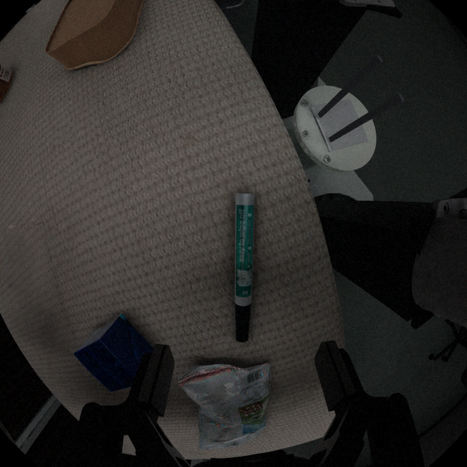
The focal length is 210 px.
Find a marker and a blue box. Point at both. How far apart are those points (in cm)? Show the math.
Marker: pixel (247, 250), depth ≈ 17.9 cm
Blue box: pixel (113, 351), depth ≈ 15.7 cm
Offset in the image plane ≈ 16.1 cm
Depth offset = 17.9 − 15.7 = 2.2 cm
Straight-line distance = √(offset in the image plane² + depth offset²) = √(16.1² + 2.2²) = 16.2 cm
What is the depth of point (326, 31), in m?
0.232
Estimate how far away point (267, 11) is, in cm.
24.5
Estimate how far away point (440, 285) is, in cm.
15.2
